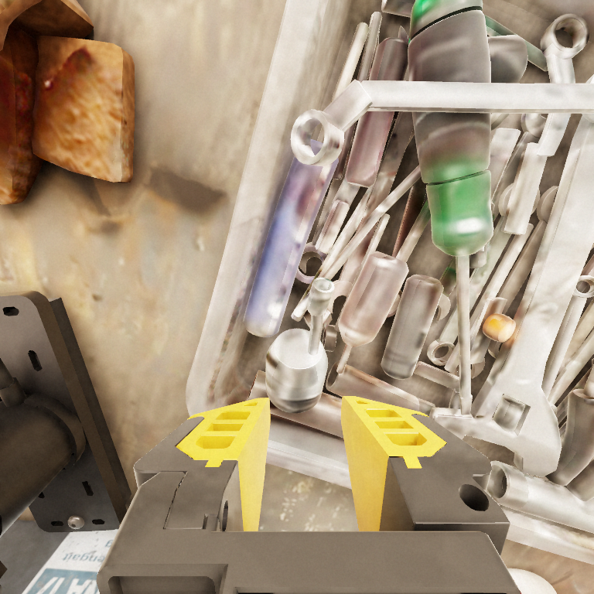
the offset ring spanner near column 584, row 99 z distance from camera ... 11.6 cm.
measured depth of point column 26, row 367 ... 19.9 cm.
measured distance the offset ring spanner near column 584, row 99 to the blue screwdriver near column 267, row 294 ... 15.4 cm.
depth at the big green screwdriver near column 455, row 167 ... 13.0 cm.
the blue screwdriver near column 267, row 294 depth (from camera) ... 16.2 cm.
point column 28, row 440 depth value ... 18.2 cm.
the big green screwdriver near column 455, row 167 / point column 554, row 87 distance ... 4.0 cm.
